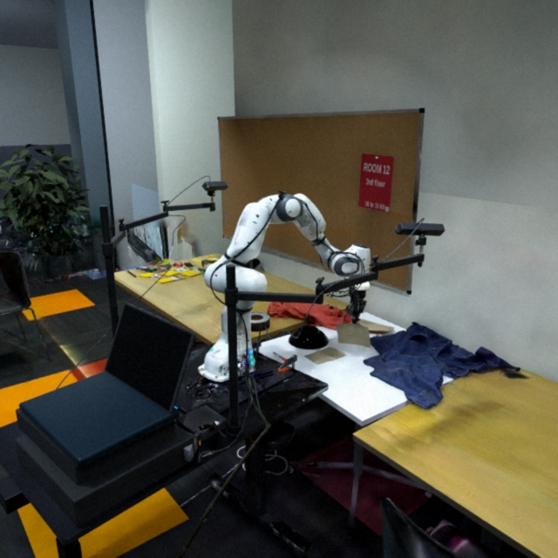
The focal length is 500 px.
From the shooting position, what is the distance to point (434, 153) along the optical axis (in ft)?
7.527

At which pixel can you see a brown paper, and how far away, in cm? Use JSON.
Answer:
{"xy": [345, 333], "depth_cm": 227.0}

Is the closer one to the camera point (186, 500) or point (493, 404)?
point (493, 404)

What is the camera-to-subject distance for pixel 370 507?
2.359 meters

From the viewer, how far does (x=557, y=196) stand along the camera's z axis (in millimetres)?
1906

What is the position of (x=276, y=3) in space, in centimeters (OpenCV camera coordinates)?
(-1.3, -162.4, 294.2)

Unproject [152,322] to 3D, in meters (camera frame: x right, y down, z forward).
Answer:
(-0.387, 0.132, 1.519)

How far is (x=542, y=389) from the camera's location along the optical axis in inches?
78.15

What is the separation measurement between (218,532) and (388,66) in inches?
90.71

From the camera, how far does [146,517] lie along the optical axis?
7.558 feet

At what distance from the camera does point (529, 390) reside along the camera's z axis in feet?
6.494

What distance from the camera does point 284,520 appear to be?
2.289 metres

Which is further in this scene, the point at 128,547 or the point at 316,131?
the point at 316,131

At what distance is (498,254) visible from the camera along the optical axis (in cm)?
213.9

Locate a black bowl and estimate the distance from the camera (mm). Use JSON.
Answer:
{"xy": [312, 336], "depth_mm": 2368}

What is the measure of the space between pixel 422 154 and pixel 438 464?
141.7cm

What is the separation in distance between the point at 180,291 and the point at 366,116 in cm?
151.6

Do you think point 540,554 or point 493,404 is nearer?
point 540,554

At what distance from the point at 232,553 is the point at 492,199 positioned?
1864 millimetres

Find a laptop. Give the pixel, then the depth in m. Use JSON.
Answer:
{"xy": [144, 362], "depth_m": 1.504}

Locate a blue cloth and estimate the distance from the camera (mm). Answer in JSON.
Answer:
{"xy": [414, 348], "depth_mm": 2300}
